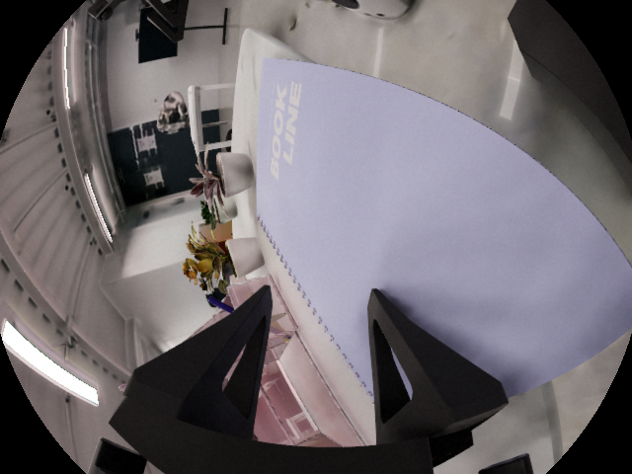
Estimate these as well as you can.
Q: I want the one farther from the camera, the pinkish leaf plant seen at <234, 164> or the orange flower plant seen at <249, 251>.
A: the orange flower plant
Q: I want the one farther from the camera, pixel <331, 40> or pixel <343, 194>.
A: pixel <331, 40>
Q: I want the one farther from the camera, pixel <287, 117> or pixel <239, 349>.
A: pixel <287, 117>
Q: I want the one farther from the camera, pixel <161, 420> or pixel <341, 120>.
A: pixel <341, 120>
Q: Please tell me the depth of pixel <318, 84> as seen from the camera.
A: 10.3 cm
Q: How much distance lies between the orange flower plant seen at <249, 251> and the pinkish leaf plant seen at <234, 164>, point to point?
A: 13.3 cm
